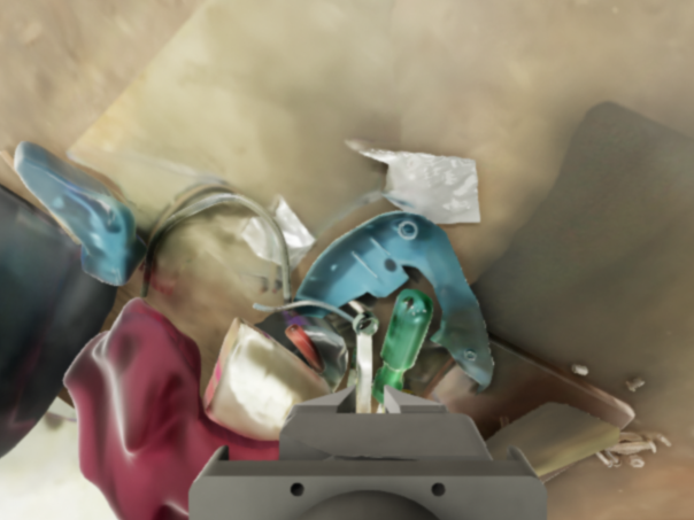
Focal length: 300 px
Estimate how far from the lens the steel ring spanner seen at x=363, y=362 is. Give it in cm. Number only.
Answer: 22.8
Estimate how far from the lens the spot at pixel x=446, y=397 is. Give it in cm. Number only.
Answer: 24.3
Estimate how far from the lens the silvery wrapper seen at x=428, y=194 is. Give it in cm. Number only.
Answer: 17.7
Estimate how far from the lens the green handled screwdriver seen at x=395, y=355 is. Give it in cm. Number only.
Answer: 21.4
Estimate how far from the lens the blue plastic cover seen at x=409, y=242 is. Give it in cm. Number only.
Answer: 19.9
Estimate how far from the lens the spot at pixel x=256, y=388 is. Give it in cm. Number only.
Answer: 18.9
